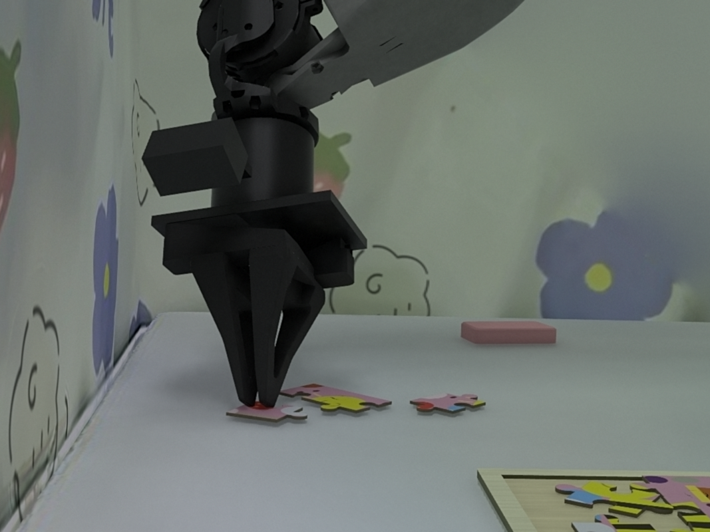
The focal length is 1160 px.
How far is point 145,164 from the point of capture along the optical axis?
0.555 m

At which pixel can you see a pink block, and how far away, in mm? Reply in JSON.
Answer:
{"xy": [480, 332], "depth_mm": 815}

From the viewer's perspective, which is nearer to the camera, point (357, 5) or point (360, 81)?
point (357, 5)

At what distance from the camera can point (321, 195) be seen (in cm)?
59.9

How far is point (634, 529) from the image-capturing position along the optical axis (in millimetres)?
427

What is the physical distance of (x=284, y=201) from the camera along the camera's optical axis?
0.605 meters

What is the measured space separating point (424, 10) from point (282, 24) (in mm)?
80

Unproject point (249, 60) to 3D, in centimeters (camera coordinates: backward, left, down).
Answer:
(-64.9, 5.9, -11.5)

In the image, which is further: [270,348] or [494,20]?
[494,20]

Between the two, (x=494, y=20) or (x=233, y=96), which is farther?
(x=494, y=20)

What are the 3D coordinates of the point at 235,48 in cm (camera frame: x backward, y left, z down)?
(-64.7, 6.7, -12.1)

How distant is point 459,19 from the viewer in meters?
0.668

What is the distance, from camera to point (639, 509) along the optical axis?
1.478ft

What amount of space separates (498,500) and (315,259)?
219mm

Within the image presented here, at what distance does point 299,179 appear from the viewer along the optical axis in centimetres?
63.2

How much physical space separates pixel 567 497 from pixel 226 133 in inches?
8.94

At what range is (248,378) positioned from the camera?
60.4 centimetres

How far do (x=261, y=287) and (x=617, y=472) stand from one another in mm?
202
